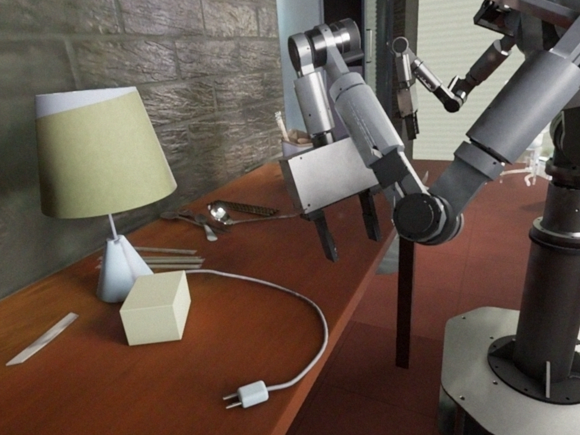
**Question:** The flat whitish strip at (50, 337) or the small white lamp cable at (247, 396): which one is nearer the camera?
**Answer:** The small white lamp cable, it seems.

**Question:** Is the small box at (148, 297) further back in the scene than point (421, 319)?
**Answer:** No

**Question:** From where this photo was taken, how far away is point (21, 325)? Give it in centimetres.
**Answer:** 63.7 cm or so.

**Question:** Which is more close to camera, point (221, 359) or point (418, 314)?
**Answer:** Point (221, 359), by the look of it.

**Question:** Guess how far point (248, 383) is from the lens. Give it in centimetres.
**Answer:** Its depth is about 48.6 cm.

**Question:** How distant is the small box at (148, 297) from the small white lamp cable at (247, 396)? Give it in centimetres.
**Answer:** The distance is about 21.9 cm.

